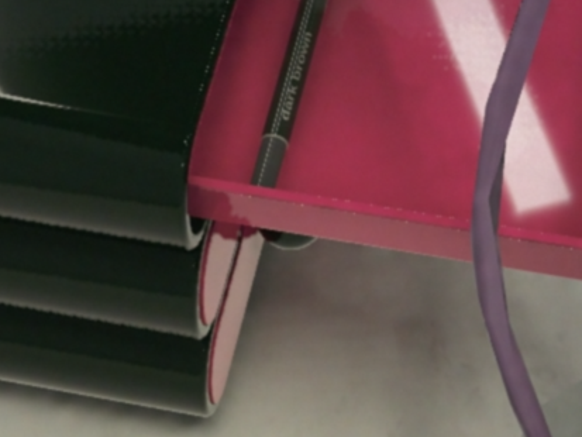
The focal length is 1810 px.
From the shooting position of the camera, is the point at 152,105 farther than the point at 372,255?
No

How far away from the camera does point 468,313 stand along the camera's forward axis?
0.782 meters

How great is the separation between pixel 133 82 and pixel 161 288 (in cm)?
8.3

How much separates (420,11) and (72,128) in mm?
164

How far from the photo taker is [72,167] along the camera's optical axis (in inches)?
24.15

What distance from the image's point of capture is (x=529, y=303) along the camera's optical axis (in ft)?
2.574

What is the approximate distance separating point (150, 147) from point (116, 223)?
3.4 centimetres

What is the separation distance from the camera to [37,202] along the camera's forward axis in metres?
0.625

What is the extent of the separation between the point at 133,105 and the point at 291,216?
0.068m

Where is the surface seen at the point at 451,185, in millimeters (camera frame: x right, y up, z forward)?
(58, 12, 658)

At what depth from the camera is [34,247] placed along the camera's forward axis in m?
0.665

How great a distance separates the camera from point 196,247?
2.154ft

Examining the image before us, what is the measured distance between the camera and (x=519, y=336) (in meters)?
0.775

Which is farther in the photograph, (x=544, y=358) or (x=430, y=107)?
(x=544, y=358)

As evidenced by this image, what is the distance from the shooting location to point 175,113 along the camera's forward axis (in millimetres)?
612

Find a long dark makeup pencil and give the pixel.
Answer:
(274, 152)

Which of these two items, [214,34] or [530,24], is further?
[214,34]

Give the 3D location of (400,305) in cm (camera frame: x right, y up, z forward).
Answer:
(4.8, -3.8, 78.5)
